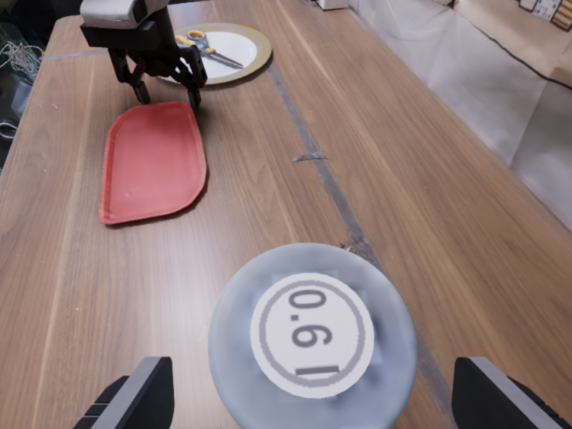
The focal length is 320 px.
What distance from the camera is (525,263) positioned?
38.2 centimetres

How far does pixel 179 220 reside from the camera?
0.424 meters

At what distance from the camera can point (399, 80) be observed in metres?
0.627

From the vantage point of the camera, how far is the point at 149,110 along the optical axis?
0.568 m

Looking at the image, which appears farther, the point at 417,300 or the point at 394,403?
the point at 417,300

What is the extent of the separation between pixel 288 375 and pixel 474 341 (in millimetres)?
314

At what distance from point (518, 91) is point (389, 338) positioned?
18.37 inches

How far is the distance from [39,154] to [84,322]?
31.7 centimetres

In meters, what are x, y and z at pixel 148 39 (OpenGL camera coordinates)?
(-0.175, 0.222, -0.407)

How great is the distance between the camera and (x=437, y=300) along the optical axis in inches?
13.98

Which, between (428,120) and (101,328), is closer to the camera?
(101,328)

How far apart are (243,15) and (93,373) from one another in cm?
83.0

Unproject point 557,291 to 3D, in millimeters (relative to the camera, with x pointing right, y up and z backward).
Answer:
(306, -86, -361)

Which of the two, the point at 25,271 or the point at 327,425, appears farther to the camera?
the point at 25,271

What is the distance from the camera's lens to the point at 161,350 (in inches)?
12.78

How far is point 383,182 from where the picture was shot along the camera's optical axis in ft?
1.519

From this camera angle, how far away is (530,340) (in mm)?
328
